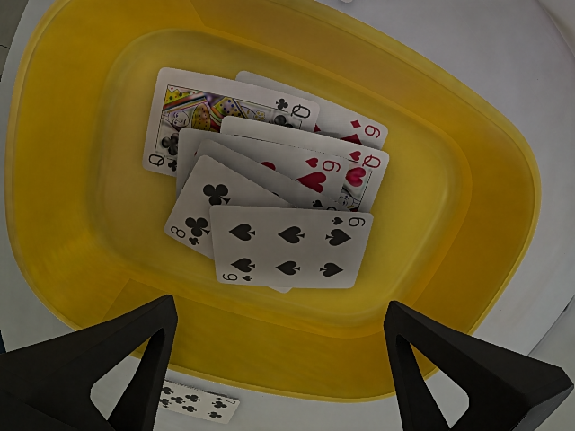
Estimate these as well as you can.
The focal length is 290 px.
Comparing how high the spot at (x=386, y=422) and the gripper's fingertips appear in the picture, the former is lower.
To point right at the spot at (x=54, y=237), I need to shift 11.9 cm left and 2.5 cm up.
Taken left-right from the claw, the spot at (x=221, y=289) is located 3.8 cm left.
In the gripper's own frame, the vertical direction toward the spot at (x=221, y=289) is down.
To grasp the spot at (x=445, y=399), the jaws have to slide right.
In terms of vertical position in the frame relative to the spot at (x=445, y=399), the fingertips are further up.
